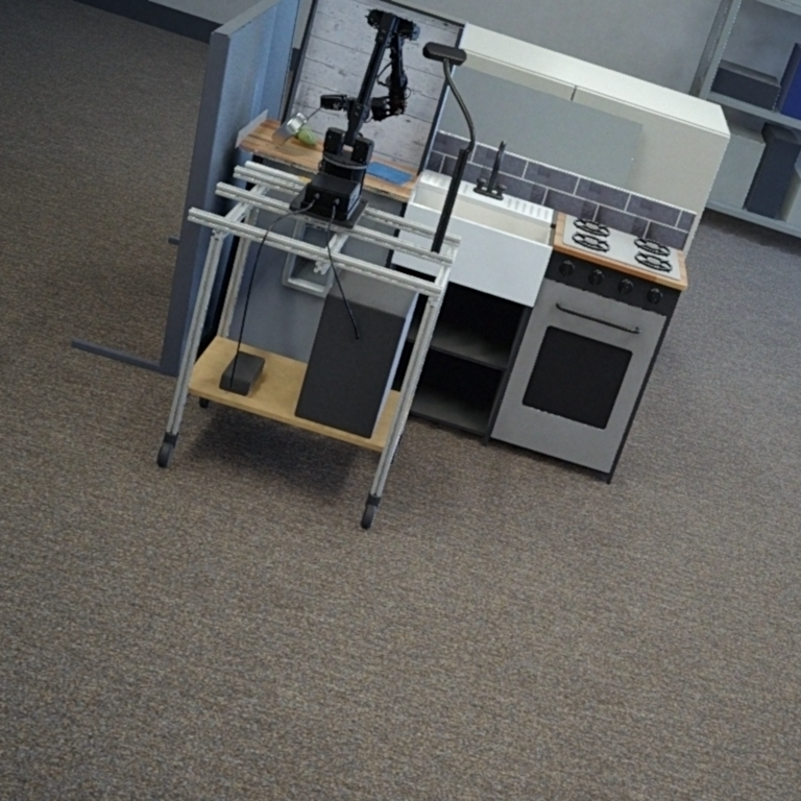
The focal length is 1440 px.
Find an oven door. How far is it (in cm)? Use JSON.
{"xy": [566, 343], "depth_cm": 330.3}
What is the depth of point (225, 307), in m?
3.064
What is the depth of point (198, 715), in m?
2.216
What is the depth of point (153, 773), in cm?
207.2
